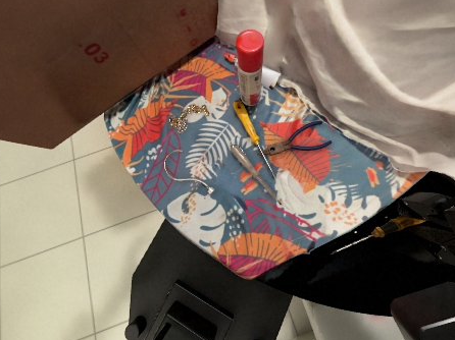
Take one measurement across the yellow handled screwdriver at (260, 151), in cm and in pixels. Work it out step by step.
Physical size ≈ 16.1 cm
Edge pixels: (235, 100), (275, 179)
Size in the image = sqrt((275 - 235)^2 + (179 - 100)^2) = 89 px
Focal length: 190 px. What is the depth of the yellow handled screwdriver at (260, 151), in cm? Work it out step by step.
Depth = focal length * physical size / size in the image = 190 * 16.1 / 89 = 34.4 cm
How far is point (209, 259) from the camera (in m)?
0.74
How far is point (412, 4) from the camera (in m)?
0.21
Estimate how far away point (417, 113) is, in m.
0.27
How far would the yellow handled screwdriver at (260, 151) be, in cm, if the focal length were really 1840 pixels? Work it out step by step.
Depth = focal length * physical size / size in the image = 1840 * 16.1 / 89 = 332.9 cm
